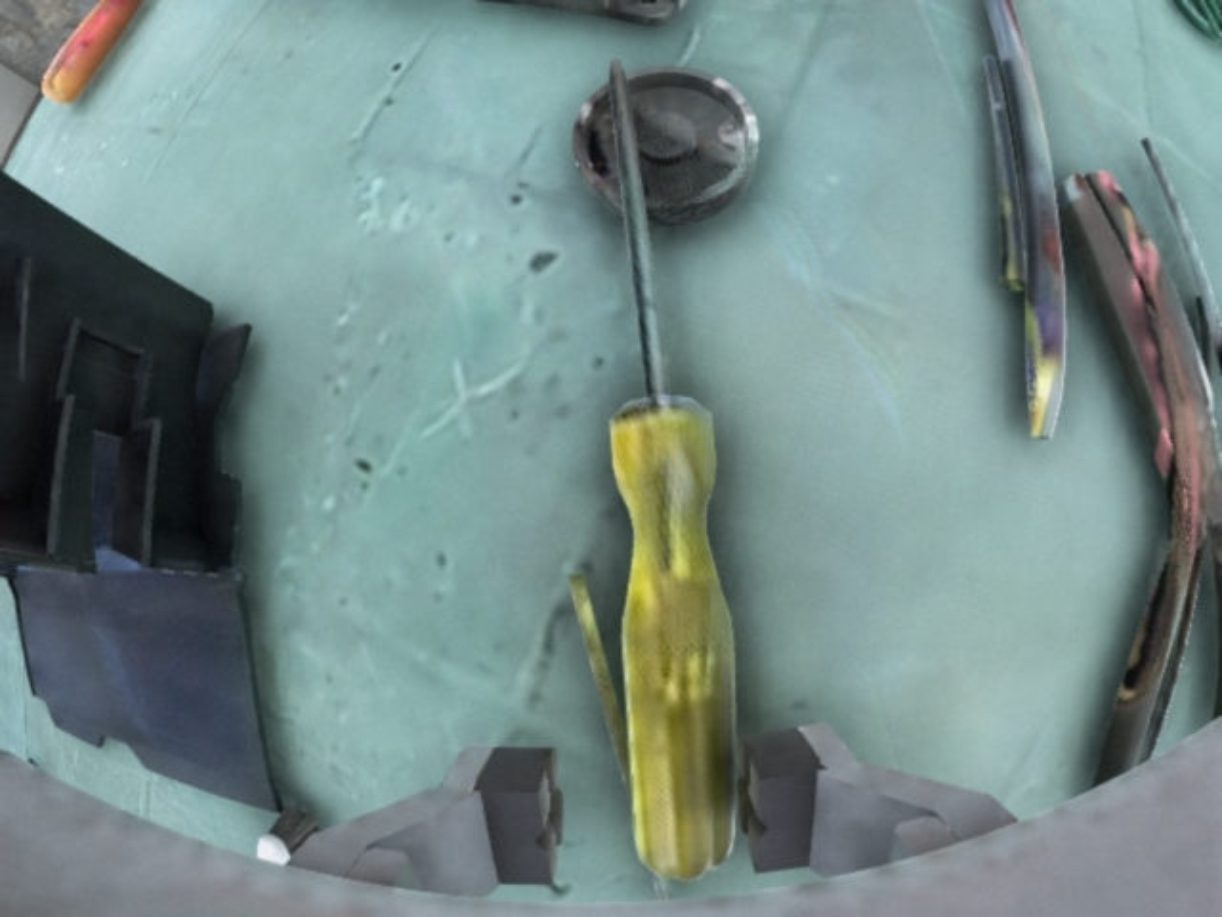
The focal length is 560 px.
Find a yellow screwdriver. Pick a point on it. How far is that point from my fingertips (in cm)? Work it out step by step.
Where the fingertips would meet: pixel (648, 775), depth ≈ 8.4 cm
Yellow screwdriver: pixel (667, 707), depth ≈ 8.0 cm
Ahead = object depth − fingertip depth = 8.0 − 8.4 = -0.4 cm
Right of the fingertips ≈ 0.2 cm
Down from the fingertips ≈ -1.5 cm
Straight-line distance = √(ahead² + right² + down²) = √((-0.4)² + 0.2² + (-1.5)²) = 1.6 cm
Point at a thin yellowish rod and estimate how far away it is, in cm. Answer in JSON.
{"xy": [589, 621], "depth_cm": 9.7}
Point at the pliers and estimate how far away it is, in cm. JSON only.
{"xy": [1194, 491], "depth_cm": 7.2}
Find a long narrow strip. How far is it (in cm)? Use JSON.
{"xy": [1043, 318], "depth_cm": 8.4}
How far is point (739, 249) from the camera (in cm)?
10.3
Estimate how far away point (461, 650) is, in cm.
10.5
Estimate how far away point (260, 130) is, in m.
0.128
